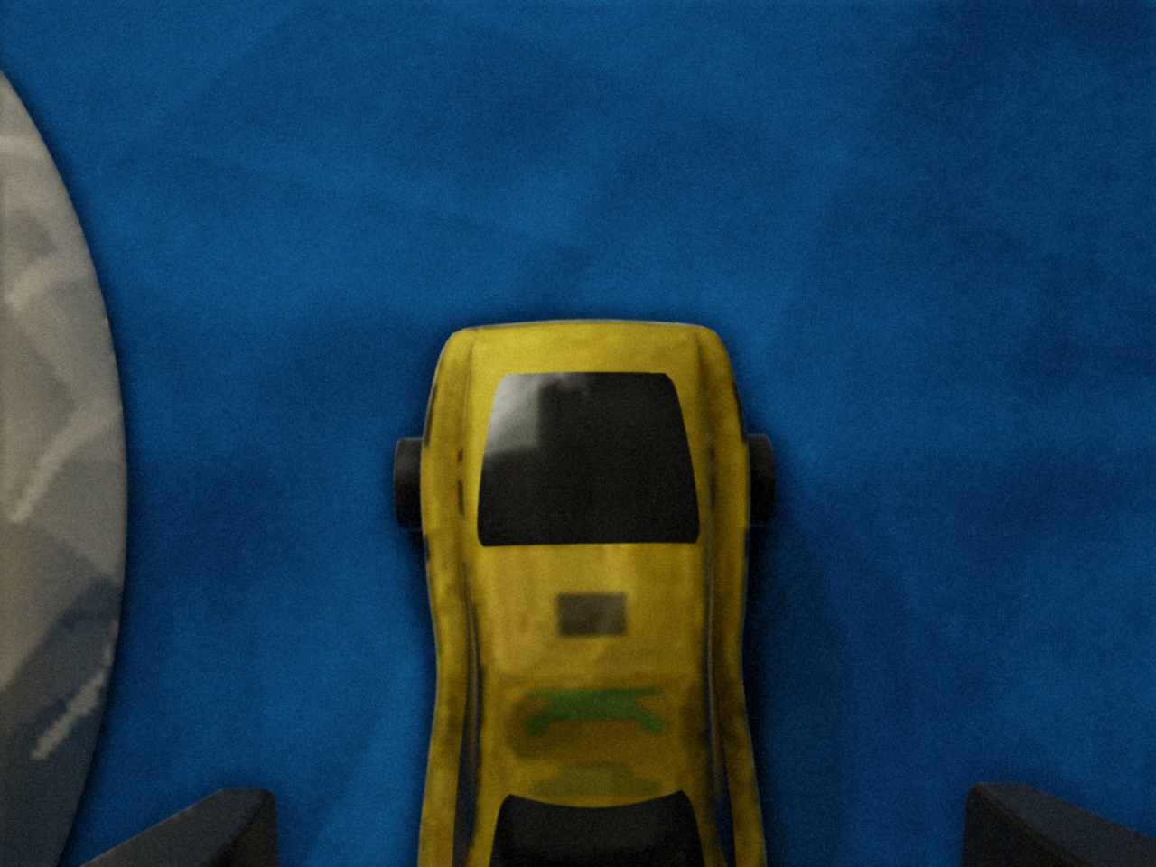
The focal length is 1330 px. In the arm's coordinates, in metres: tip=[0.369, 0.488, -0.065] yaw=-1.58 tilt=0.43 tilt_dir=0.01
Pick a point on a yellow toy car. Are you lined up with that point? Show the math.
Yellow toy car: at (619, 508)
Where the gripper would land: (616, 842)
Offset right in the picture ~ 0.000 m
Offset up in the picture ~ 0.029 m
Picture right, in the arm's axes = (cos(yaw), sin(yaw)) = (cos(-1.58), sin(-1.58)) = (-0.009, -1.000)
Picture up, in the arm's axes = (-sin(yaw), cos(yaw)) = (1.000, -0.009)
Move = offset right * picture right + offset up * picture up = 0.000 * (-0.009, -1.000) + 0.029 * (1.000, -0.009) = (0.029, 0.000) m
Target = tip + move = (0.369, 0.488) + (0.029, 0.000) = (0.398, 0.488) m
Length of the move = sqrt(0.029**2 + 0.000**2) = 0.029 m
Lined up (within 0.02 m)? 0.029 >= 0.02, so no
